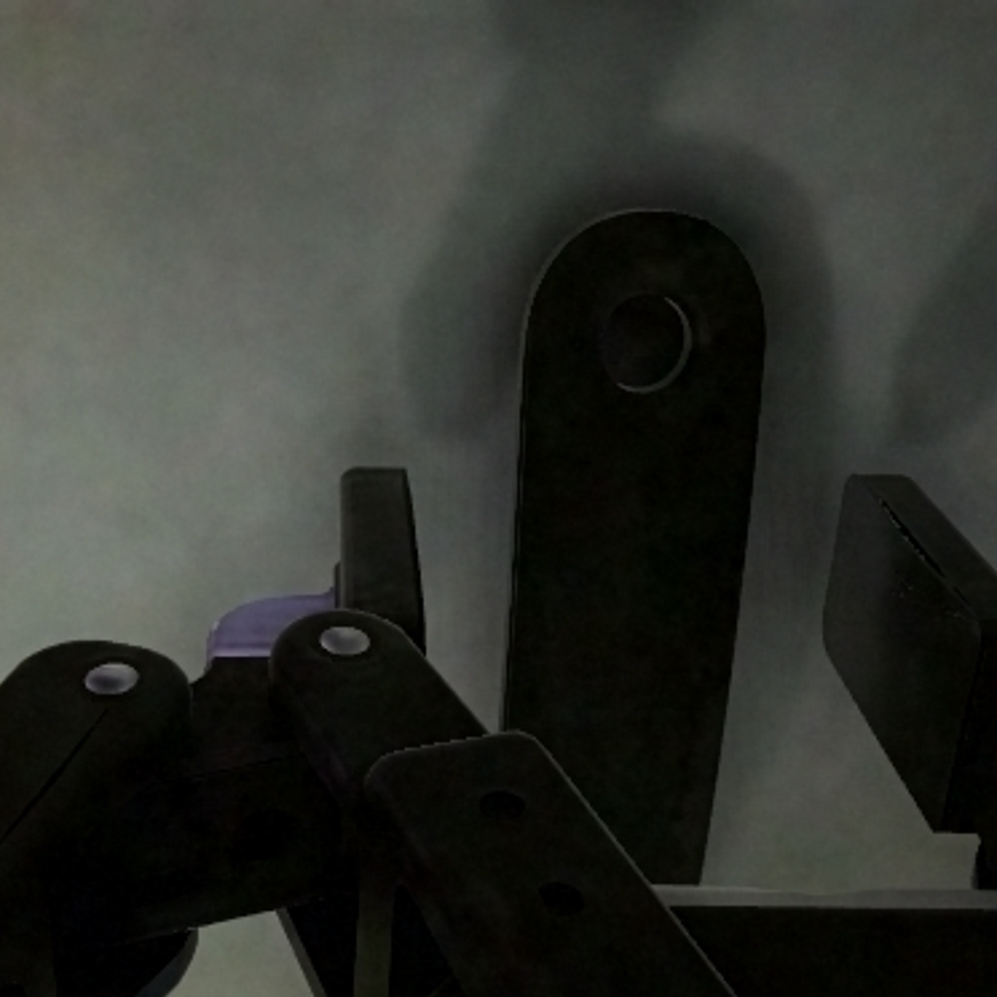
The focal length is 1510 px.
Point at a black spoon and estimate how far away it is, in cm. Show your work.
Position in the image: (655, 483)
Endpoints: (509, 534), (744, 553)
Size in pixels = sqrt((744 - 509)**2 + (553 - 534)**2) = 236 px
Real size ~ 2.6 cm
Depth = focal length * real size / size in pixels = 1510 * 2.6 / 236 = 16.6 cm
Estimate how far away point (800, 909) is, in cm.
9.6
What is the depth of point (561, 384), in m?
0.156
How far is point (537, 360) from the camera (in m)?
0.155
